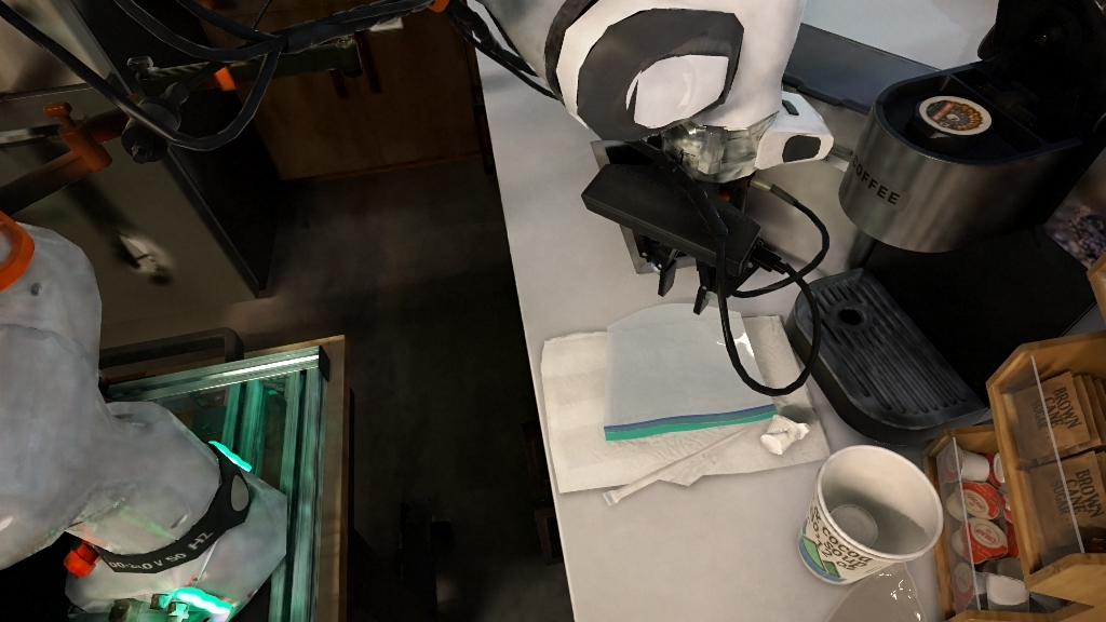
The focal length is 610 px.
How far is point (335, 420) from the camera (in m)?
0.800
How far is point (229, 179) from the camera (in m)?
1.832
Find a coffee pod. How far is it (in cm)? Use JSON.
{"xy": [947, 107], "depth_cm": 48.1}
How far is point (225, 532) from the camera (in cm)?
56.9
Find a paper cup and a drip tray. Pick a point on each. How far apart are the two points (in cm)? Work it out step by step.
Paper cup: at (897, 508), depth ≈ 50.3 cm
Drip tray: at (912, 392), depth ≈ 60.7 cm
Gap in the image plane ≈ 11.0 cm
Depth gap = 60.7 - 50.3 = 10.4 cm
Total distance = sqrt(gap in the image plane^2 + depth gap^2) = sqrt(11.0^2 + 10.4^2) = 15.1 cm
